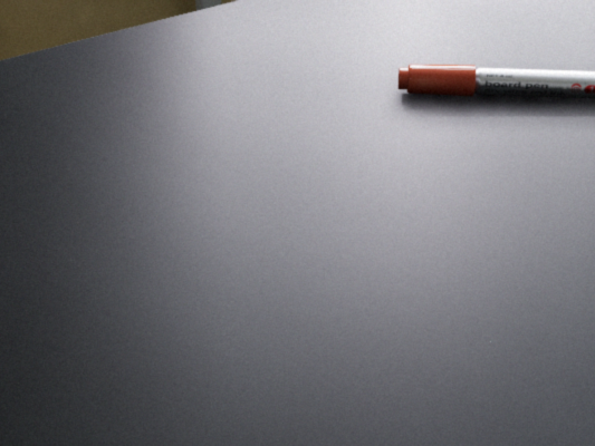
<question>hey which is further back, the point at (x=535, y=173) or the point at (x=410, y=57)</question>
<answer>the point at (x=410, y=57)</answer>
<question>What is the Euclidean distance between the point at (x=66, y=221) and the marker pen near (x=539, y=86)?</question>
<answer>around 291 millimeters</answer>
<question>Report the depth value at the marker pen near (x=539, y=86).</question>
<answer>around 488 millimeters</answer>
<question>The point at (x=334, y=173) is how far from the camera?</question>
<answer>around 446 millimeters</answer>
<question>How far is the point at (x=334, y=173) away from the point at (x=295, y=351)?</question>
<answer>around 131 millimeters</answer>
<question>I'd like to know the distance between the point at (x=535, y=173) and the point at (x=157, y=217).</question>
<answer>around 207 millimeters</answer>
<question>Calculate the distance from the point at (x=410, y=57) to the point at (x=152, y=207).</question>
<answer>around 220 millimeters</answer>
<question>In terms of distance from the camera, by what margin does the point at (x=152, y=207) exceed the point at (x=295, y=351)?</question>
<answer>around 81 millimeters</answer>
